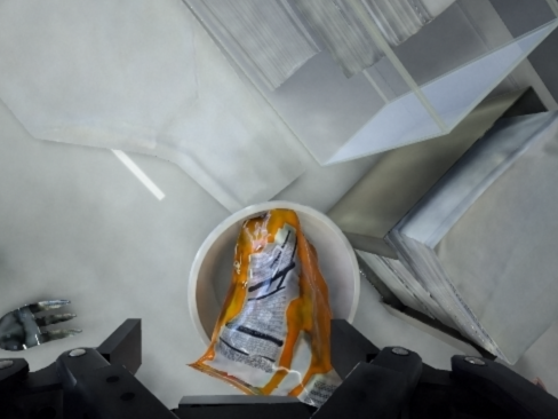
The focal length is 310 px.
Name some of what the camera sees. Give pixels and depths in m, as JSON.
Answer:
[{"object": "white flat sheet", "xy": [142, 82], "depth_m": 0.274}, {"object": "fork", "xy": [17, 337], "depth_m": 0.238}]

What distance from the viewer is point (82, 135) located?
0.843 ft

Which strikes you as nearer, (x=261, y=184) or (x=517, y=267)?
(x=517, y=267)

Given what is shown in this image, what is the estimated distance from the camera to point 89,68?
0.26 m

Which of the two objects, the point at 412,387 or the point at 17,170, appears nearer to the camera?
the point at 412,387

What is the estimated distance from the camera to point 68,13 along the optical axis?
0.828 ft

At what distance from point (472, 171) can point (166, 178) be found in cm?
24.6

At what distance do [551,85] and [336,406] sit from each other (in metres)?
0.32

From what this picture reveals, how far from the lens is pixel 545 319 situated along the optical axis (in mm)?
248

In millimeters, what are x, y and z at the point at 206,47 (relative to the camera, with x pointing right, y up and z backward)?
(-74, 155, -293)

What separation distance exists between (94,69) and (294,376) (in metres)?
0.31

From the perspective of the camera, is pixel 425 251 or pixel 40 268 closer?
pixel 425 251

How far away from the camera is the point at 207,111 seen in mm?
294

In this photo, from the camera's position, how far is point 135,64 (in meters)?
0.27

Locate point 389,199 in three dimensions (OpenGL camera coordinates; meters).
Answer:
(0.085, 0.007, -0.267)

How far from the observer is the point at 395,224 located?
231 mm

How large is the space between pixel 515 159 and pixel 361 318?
0.21 metres

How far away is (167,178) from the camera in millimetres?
284
